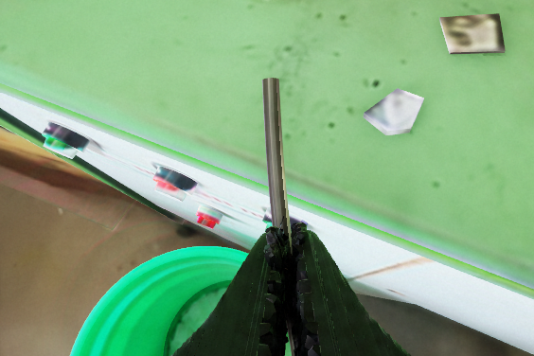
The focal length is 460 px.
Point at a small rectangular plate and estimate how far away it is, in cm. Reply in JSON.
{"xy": [479, 41], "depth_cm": 18.2}
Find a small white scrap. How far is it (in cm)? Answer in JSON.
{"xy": [405, 109], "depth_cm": 17.4}
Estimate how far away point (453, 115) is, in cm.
17.6
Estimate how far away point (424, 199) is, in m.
0.166
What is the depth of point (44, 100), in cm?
18.2
